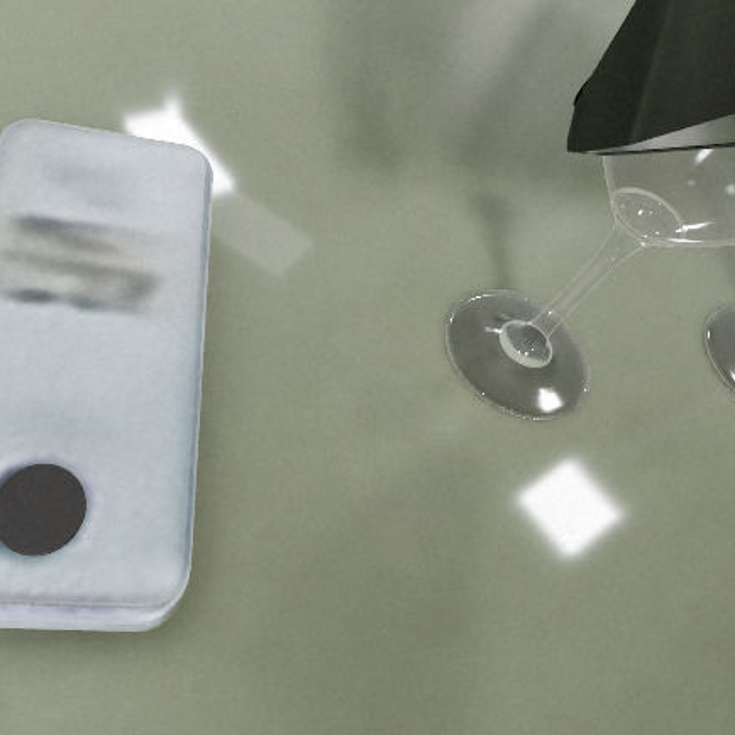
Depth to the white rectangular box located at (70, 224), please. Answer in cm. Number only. 16
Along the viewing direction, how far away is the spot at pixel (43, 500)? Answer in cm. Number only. 12
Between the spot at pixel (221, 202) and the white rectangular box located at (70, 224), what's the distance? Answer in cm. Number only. 7
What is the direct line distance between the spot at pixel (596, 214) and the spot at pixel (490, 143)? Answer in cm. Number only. 6
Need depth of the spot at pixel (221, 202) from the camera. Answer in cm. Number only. 22
